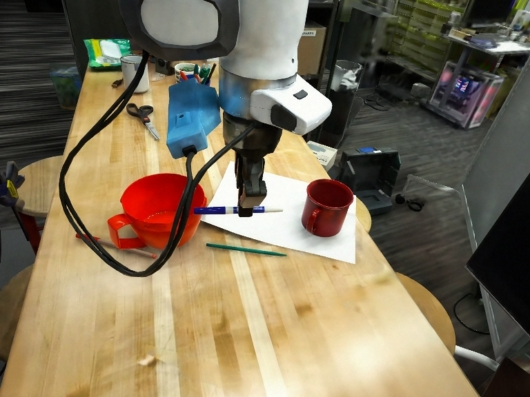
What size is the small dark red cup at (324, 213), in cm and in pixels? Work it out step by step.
Actual size ≈ 11.4 cm
Edges: (319, 236), (333, 179)
Apparent size = √((333 − 319)² + (236 − 179)²) = 59 px
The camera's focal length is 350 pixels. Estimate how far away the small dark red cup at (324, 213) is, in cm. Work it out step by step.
Depth = focal length × actual size ÷ apparent size = 350 × 11.4 ÷ 59 = 67.6 cm
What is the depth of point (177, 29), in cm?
31.8
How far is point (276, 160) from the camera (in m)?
0.873
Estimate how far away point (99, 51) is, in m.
1.227
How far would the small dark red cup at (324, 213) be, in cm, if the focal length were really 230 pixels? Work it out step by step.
Depth = focal length × actual size ÷ apparent size = 230 × 11.4 ÷ 59 = 44.4 cm
